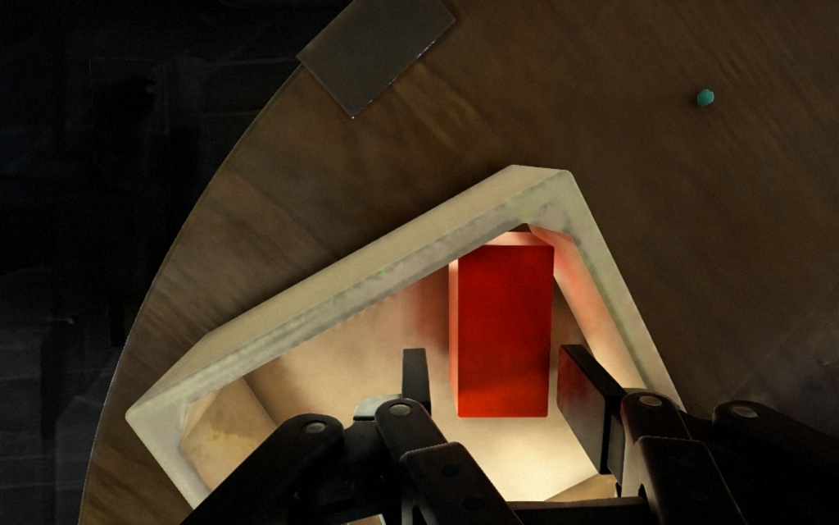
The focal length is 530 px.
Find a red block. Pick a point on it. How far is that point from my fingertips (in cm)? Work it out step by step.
Where the fingertips would meet: pixel (489, 372), depth ≈ 16.7 cm
Red block: pixel (517, 290), depth ≈ 16.1 cm
Forward = object depth − fingertip depth = 16.1 − 16.7 = -0.6 cm
Right of the fingertips ≈ 0.8 cm
Down from the fingertips ≈ -2.6 cm
Straight-line distance = √(forward² + right² + down²) = √((-0.6)² + 0.8² + (-2.6)²) = 2.8 cm
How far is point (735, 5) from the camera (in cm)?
18.0
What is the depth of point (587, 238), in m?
0.133
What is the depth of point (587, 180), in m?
0.191
